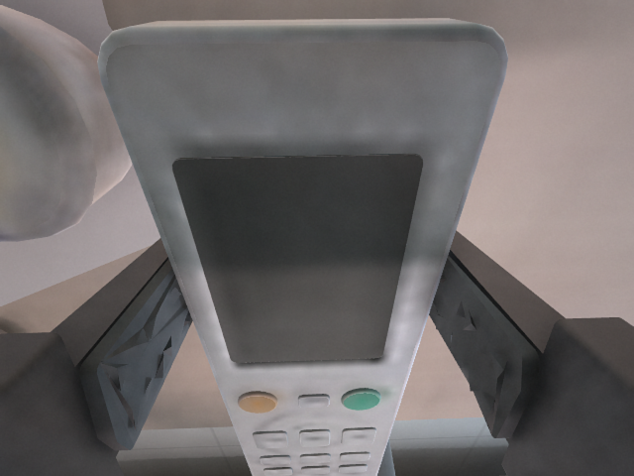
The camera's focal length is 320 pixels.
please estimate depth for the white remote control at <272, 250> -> 5.0 cm
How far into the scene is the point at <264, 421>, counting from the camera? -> 8.8 cm
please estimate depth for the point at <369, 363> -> 7.1 cm
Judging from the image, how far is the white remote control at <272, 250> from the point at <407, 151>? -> 2.5 cm
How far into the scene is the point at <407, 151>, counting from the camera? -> 4.1 cm
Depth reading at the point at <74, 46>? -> 9.0 cm
